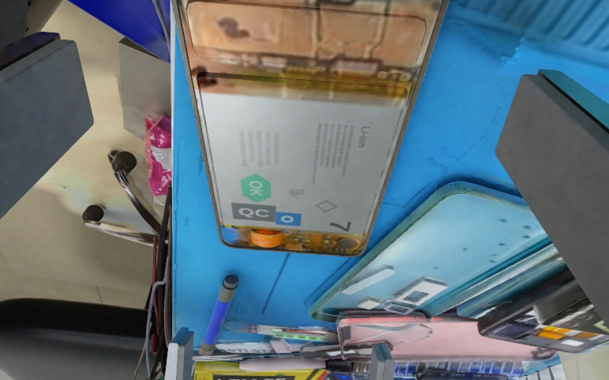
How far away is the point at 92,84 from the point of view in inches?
42.86

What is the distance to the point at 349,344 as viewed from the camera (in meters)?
0.33

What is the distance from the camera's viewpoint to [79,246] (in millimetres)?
1776

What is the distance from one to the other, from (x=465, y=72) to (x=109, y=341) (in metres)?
1.10

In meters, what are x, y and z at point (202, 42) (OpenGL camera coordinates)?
(-0.029, 0.041, -0.123)

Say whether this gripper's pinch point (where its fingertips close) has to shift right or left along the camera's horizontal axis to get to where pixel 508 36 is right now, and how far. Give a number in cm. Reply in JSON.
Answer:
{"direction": "right", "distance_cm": 6.0}

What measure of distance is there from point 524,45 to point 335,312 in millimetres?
210

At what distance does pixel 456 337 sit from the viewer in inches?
12.26

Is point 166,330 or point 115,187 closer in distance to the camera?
point 166,330

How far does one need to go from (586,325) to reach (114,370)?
118.5 cm

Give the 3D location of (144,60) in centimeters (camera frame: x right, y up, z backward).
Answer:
(-26.1, 21.2, -71.4)

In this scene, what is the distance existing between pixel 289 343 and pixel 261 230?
0.18 meters

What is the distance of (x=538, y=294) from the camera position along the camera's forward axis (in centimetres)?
22.7

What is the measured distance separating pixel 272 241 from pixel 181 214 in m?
0.05

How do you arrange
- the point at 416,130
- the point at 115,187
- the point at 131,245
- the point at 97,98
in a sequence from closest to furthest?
the point at 416,130 < the point at 97,98 < the point at 115,187 < the point at 131,245

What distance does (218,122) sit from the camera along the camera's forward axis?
147 mm

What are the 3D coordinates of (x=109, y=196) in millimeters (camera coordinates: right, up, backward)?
(-661, -23, -1479)

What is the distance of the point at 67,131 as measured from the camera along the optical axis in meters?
0.08

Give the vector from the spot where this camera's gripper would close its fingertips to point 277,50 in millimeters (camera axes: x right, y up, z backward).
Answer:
(-6, 21, -36)

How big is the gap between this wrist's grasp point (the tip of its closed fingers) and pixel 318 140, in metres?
0.07

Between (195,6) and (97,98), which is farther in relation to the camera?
(97,98)

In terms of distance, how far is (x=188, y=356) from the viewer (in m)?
0.21

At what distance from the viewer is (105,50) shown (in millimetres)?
1005

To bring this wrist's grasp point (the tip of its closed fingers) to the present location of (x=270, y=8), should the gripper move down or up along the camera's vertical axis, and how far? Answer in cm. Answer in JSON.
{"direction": "up", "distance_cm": 2.9}

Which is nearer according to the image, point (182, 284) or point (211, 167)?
point (211, 167)

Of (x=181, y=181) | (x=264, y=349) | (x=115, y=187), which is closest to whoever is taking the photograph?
(x=181, y=181)

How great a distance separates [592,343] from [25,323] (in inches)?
43.96
